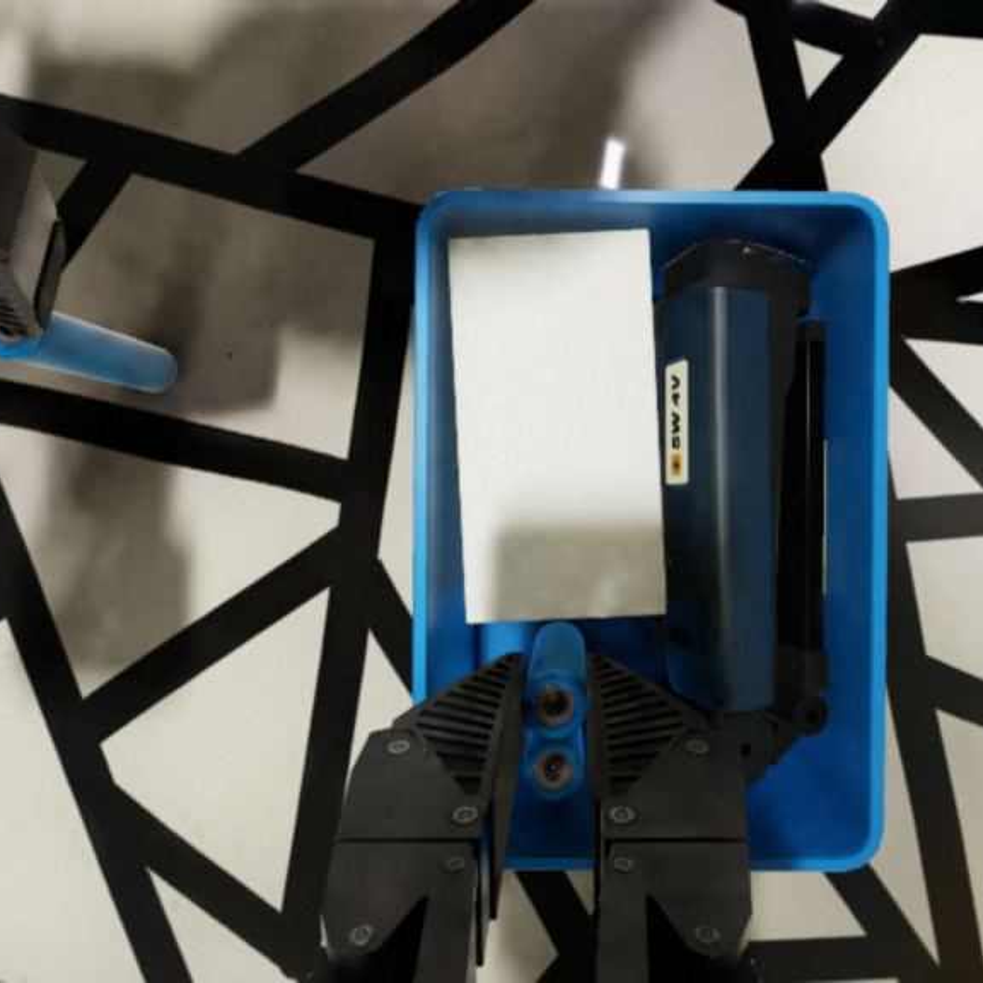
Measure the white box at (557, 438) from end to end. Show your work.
Physical span ≈ 11.1 cm
Endpoints: (548, 234), (566, 619)
Apparent span = √((566 - 548)² + (619 - 234)²) = 385 px
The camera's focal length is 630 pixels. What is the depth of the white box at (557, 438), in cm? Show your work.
Distance = focal length × physical span / apparent span = 630 × 11.1 / 385 = 18.2 cm
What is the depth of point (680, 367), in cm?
19.7
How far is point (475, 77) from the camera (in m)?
0.26
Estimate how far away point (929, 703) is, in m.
0.26
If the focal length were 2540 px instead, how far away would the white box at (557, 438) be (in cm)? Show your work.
Distance = focal length × physical span / apparent span = 2540 × 11.1 / 385 = 73.2 cm
